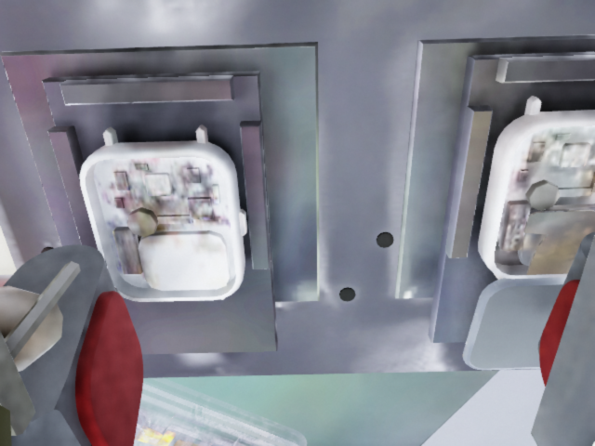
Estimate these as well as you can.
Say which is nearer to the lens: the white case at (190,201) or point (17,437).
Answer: Point (17,437).
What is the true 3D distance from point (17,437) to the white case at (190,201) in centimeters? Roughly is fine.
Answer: 6 centimetres.
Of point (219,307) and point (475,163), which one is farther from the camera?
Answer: Point (219,307).
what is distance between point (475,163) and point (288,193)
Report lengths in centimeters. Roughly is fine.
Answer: 5 centimetres.
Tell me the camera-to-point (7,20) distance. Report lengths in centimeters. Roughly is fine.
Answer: 11 centimetres.
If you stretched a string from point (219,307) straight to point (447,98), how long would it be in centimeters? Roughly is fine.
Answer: 9 centimetres.
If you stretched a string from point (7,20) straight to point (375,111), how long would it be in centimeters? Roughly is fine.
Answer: 9 centimetres.
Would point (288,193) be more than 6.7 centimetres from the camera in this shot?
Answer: Yes.
